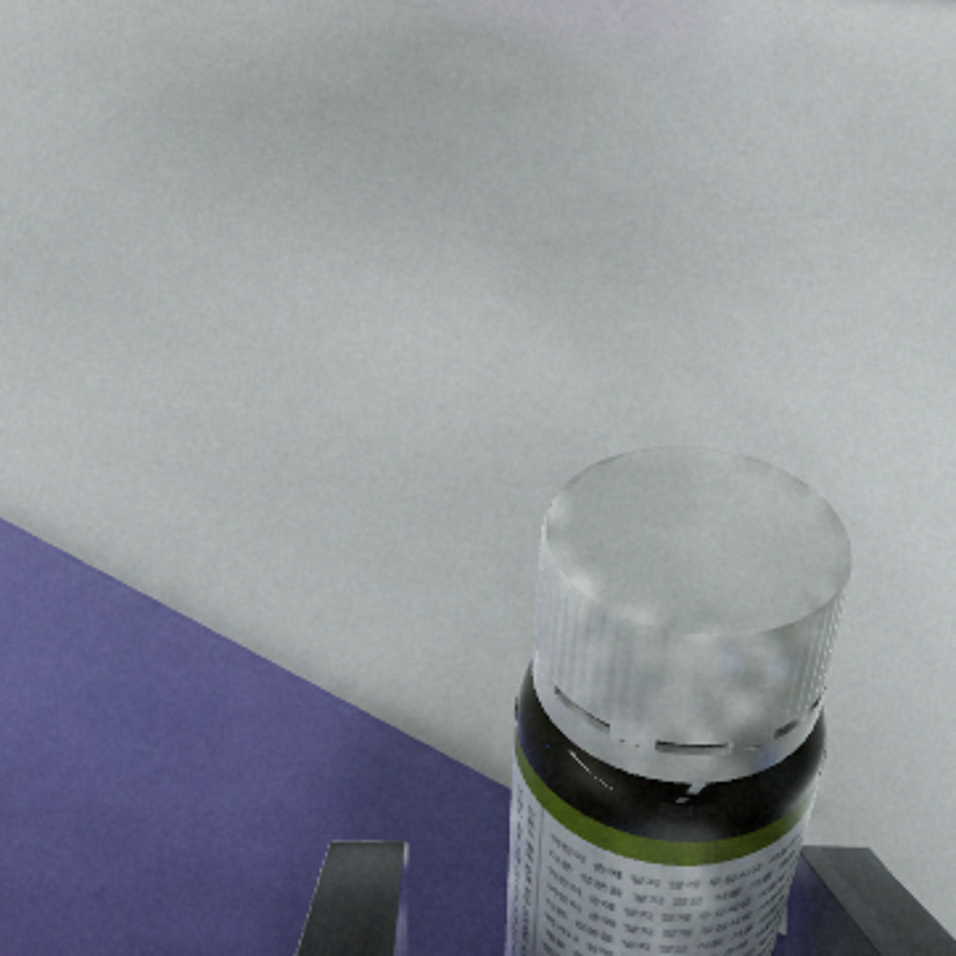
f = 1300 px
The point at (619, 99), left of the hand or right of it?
Right

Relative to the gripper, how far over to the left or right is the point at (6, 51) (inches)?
Left by 5.9 in

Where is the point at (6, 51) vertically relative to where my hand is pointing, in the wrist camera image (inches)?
Up by 6.2 in

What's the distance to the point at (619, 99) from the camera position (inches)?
14.4 in

